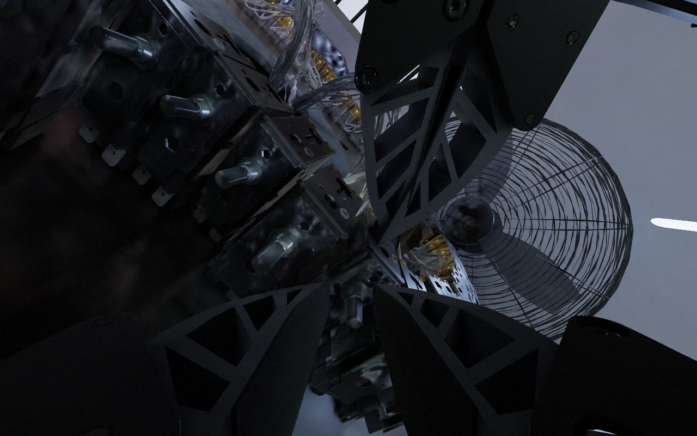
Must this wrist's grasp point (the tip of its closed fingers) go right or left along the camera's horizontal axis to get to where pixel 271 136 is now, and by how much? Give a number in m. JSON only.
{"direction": "left", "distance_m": 0.028}

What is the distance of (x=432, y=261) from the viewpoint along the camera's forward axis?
335 millimetres

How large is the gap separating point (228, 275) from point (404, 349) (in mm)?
73

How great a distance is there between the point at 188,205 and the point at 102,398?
128 millimetres

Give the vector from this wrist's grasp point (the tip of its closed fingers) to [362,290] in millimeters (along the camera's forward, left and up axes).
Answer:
(5, -5, 7)

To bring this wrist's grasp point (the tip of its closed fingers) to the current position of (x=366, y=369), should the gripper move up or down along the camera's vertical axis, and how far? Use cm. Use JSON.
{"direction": "down", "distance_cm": 2.2}

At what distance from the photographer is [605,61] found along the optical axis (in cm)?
99.2

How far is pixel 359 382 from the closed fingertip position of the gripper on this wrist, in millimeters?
33

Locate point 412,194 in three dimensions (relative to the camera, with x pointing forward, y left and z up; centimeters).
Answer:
(9.8, -2.3, 0.8)

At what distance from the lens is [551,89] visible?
72 mm

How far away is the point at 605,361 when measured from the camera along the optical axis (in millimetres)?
32

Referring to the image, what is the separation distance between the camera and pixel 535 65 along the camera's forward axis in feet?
0.227

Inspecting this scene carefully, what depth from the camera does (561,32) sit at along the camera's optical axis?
0.065m

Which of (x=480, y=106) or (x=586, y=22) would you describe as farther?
(x=480, y=106)

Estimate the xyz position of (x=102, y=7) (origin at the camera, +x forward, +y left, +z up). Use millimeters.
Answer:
(77, 68, 58)

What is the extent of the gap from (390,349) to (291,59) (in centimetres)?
31.3

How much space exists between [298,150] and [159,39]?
0.178 feet

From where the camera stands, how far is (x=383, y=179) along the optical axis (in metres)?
0.108

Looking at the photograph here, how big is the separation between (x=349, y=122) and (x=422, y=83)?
0.596 metres

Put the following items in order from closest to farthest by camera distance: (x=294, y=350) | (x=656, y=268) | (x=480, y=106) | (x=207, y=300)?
(x=294, y=350) < (x=480, y=106) < (x=207, y=300) < (x=656, y=268)

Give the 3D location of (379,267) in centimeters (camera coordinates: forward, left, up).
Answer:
(10.4, -1.2, -1.9)

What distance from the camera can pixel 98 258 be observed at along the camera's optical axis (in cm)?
9.2

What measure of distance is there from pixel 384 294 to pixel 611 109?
4.327 ft

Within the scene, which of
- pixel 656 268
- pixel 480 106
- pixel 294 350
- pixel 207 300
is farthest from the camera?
pixel 656 268

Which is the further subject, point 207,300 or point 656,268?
point 656,268

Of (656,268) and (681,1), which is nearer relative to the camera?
(681,1)

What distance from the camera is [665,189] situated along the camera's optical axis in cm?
86.3
